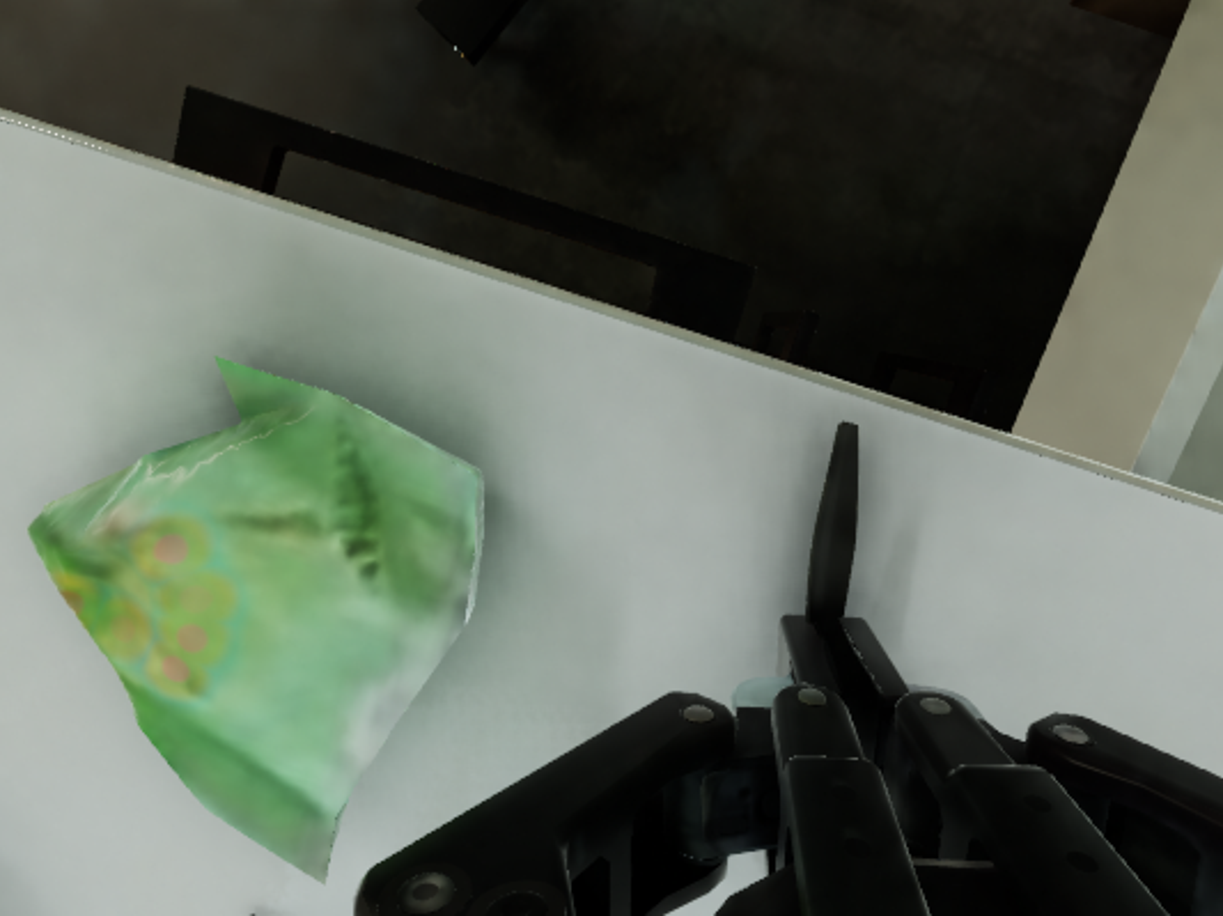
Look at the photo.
### What width must the gripper clear to close on the green snack wrapper at [281, 540] (m)? Return JSON.
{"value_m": 0.084}

### What's the range from the camera to the green snack wrapper at [281, 540] (m)? Return JSON.
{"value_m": 0.145}

